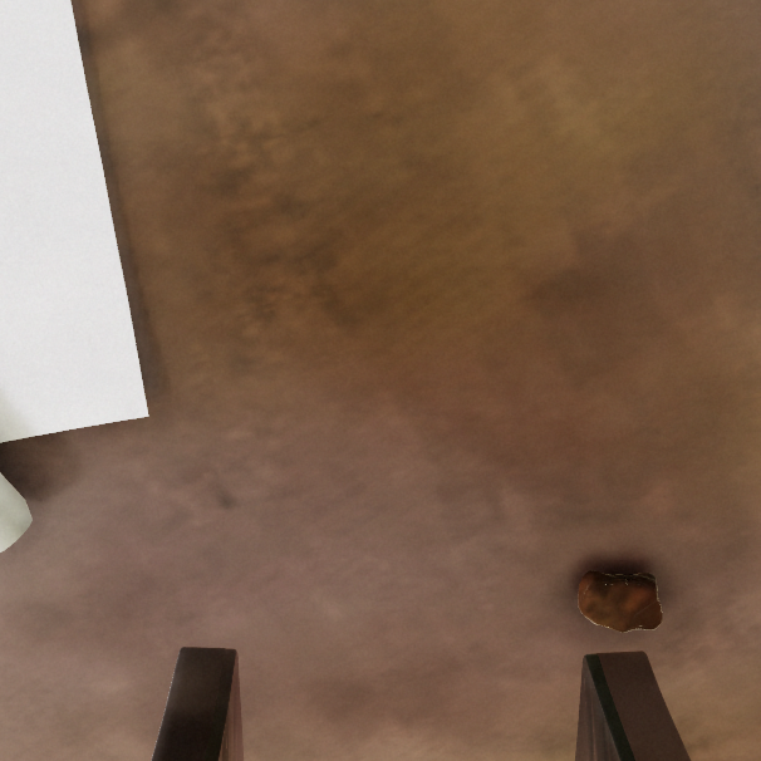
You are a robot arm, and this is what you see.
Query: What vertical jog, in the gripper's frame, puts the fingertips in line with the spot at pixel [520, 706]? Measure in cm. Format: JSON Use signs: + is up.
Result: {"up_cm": -5.9}
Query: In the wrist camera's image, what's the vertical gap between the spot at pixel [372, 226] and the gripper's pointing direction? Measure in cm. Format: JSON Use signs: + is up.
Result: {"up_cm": 4.6}
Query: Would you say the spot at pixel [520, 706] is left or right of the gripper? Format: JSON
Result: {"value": "right"}
